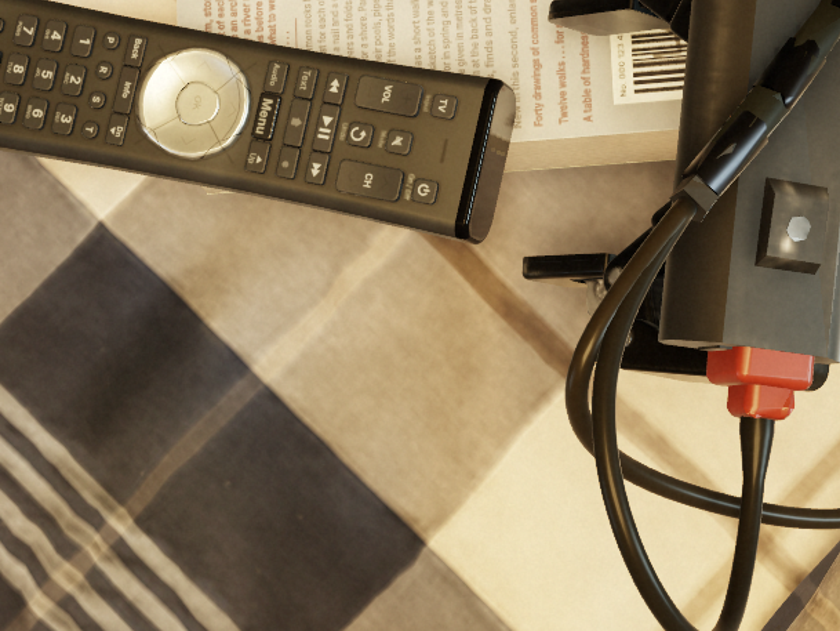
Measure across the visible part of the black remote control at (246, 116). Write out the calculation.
Real size ~ 4.7 cm
Endpoints: (233, 191), (260, 41)
Size in pixels = sqrt((260 - 233)**2 + (191 - 41)**2) = 152 px
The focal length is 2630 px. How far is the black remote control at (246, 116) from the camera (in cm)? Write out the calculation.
Depth = focal length * real size / size in pixels = 2630 * 4.7 / 152 = 81.3 cm
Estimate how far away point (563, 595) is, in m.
0.824
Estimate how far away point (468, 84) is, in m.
0.800
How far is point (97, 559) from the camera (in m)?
0.834
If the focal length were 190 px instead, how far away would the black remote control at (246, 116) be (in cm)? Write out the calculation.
Depth = focal length * real size / size in pixels = 190 * 4.7 / 152 = 5.9 cm
